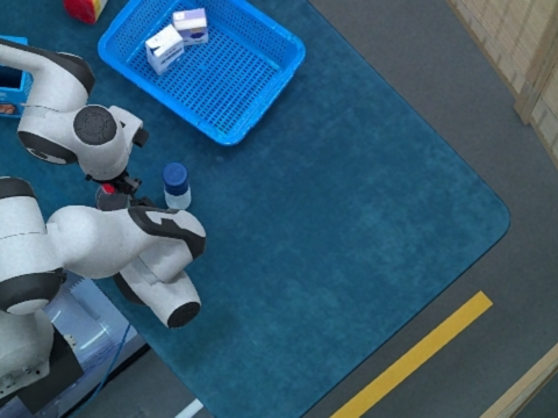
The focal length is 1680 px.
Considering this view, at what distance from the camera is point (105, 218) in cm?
268.6

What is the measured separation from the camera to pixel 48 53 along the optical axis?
9.226 ft

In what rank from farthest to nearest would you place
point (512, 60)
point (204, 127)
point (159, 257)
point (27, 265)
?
1. point (512, 60)
2. point (204, 127)
3. point (159, 257)
4. point (27, 265)

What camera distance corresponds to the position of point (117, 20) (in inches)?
131.10

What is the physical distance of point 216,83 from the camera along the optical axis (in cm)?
340.9

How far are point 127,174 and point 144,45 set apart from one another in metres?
0.523

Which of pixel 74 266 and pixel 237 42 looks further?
pixel 237 42

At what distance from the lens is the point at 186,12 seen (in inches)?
132.20

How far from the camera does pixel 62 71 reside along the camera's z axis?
281.3 centimetres

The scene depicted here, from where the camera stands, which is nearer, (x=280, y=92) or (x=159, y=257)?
(x=159, y=257)

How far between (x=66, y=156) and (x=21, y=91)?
473 millimetres

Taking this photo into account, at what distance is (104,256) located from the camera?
8.779 feet

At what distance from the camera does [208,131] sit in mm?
3273

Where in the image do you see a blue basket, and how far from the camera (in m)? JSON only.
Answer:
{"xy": [293, 51], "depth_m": 3.344}

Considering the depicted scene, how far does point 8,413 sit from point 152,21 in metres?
0.889

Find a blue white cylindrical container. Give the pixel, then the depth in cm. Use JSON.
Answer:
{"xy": [172, 202], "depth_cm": 328.0}

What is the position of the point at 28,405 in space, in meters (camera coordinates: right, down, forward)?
(-0.516, 0.406, 3.454)

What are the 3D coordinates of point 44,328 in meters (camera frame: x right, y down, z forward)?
(-0.446, 0.227, 3.198)

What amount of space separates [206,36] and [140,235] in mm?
747

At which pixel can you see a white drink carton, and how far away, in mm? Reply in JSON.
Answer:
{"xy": [167, 47], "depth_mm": 3315}
